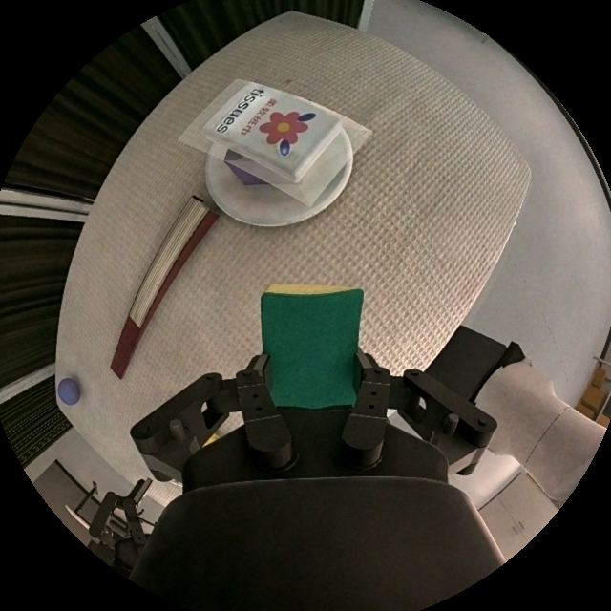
How far is the purple ball at pixel (65,387) from me, looking through this camera?
(A) 0.25 meters
(B) 0.14 meters
A

From this vantage point, how far off is the folding fan at pixel (148,301)?
(A) 0.11 meters
(B) 0.24 meters
B

Could you estimate how far the white packet at pixel (255,131) is from the camera?
(A) 0.14 meters
(B) 0.09 meters
A

Along the viewing direction, how far away is the spot at pixel (462,285)?
(A) 0.61 meters
(B) 0.39 meters
(C) 0.16 meters
(D) 0.25 meters
D

Find the depth of the spot at pixel (340,53).
(A) 0.09 meters
(B) 0.02 meters
(C) 0.19 meters
(D) 0.05 meters
C

Hey, which is nearer the camera, the spot at pixel (452,241) or the spot at pixel (411,405)?
(A) the spot at pixel (452,241)
(B) the spot at pixel (411,405)
B

